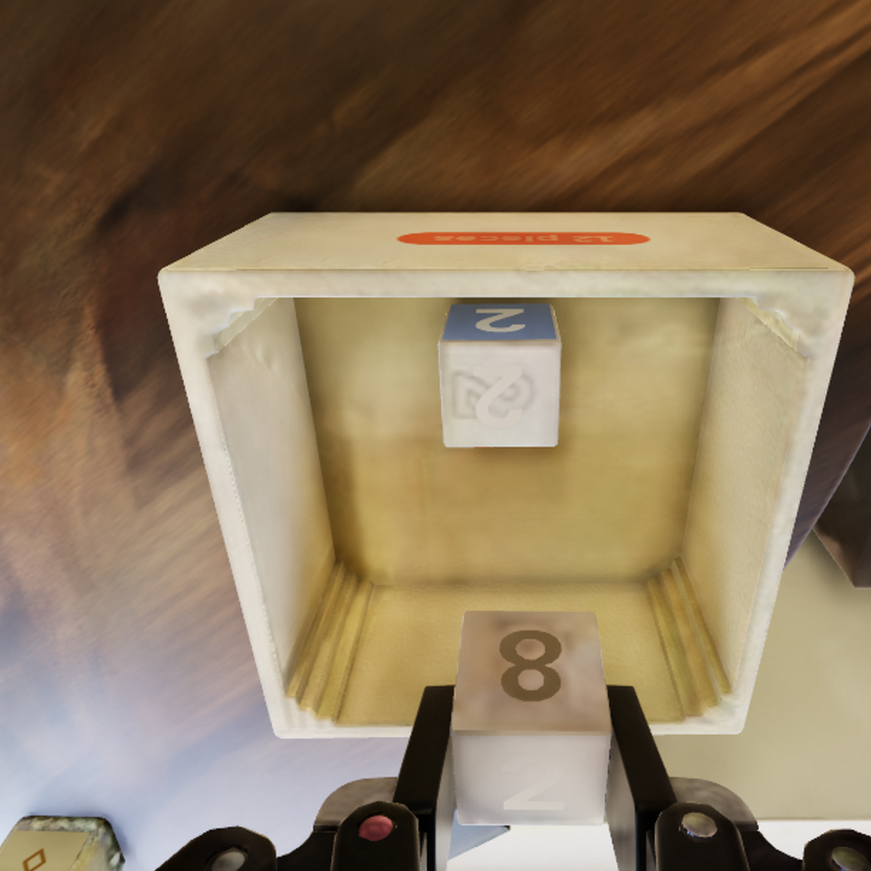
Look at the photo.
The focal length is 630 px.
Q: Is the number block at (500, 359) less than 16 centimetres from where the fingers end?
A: Yes
